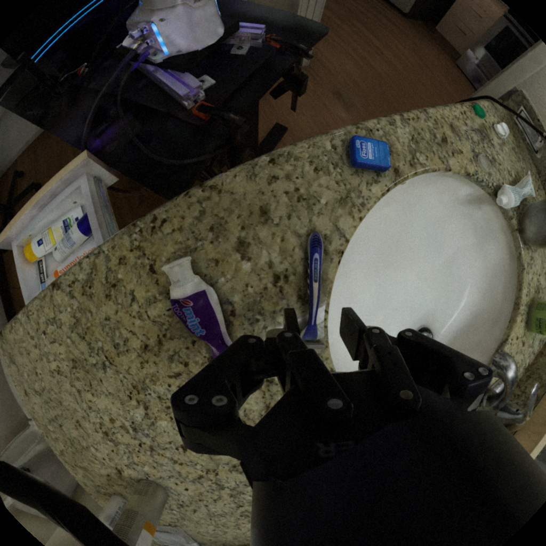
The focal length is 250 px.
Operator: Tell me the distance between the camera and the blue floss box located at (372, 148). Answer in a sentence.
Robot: From the look of it, the blue floss box located at (372, 148) is 9.8 inches from the camera.
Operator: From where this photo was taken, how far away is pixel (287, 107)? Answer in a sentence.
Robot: Measured from the camera, pixel (287, 107) is 43.3 inches away.
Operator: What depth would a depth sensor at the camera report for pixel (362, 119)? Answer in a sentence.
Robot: In camera coordinates, pixel (362, 119) has a depth of 44.3 inches.
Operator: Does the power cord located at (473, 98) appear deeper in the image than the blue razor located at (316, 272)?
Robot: Yes.
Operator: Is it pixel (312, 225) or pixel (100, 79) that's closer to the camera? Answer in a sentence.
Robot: Of pixel (312, 225) and pixel (100, 79), the one in front from the camera's view is pixel (312, 225).
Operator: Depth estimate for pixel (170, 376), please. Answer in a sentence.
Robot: From the lens, pixel (170, 376) is about 9.8 inches away.
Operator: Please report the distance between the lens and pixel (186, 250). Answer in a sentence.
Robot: Along the camera's viewing axis, pixel (186, 250) is 9.9 inches out.
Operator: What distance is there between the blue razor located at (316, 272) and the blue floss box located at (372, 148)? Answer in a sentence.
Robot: Measured point to point, the blue razor located at (316, 272) and the blue floss box located at (372, 148) are 6.5 inches apart.
